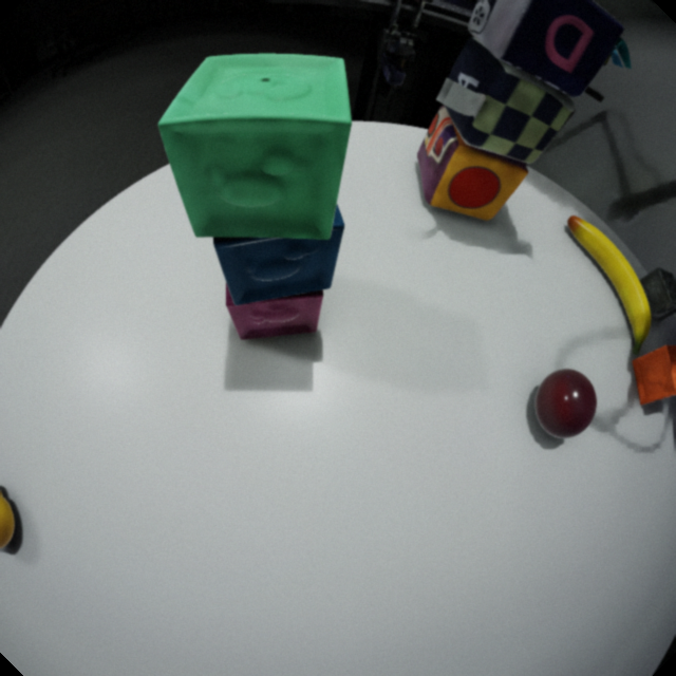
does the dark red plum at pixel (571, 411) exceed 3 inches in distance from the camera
Yes
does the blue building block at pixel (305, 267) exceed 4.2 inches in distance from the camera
Yes
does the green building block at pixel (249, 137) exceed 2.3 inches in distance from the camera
Yes
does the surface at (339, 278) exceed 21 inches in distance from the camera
No
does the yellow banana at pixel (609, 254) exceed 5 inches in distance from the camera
Yes
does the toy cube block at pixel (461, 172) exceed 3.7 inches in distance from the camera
Yes
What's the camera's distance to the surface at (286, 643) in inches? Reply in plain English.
It's roughly 5.5 inches from the lens.
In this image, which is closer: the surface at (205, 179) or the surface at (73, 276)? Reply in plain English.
Looks like the surface at (205, 179).
